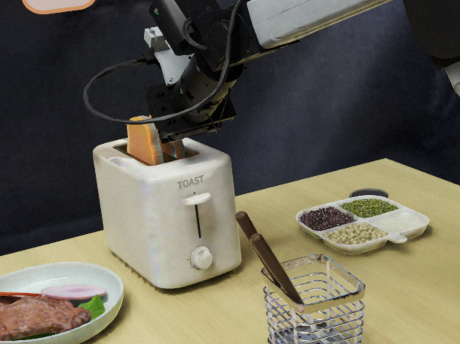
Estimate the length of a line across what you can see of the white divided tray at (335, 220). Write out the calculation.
Actual size ≈ 16.3 cm
Edges: (313, 235), (415, 211)
Size in the image = √((415 - 313)² + (235 - 211)²) = 105 px
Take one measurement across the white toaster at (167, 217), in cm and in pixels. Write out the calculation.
Actual size ≈ 16.1 cm
Edges: (162, 164), (175, 288)
Size in the image = √((175 - 162)² + (288 - 164)²) = 125 px
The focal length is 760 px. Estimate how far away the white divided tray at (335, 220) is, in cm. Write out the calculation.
Depth = focal length × actual size / size in the image = 760 × 16.3 / 105 = 118.0 cm
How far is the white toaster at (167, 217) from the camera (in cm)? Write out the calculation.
Depth = focal length × actual size / size in the image = 760 × 16.1 / 125 = 97.9 cm
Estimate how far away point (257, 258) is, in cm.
106.7
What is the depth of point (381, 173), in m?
1.346
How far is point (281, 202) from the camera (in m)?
1.259
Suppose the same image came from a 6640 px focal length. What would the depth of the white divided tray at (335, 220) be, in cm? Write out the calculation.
Depth = focal length × actual size / size in the image = 6640 × 16.3 / 105 = 1030.8 cm
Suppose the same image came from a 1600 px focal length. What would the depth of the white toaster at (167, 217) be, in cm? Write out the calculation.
Depth = focal length × actual size / size in the image = 1600 × 16.1 / 125 = 206.1 cm
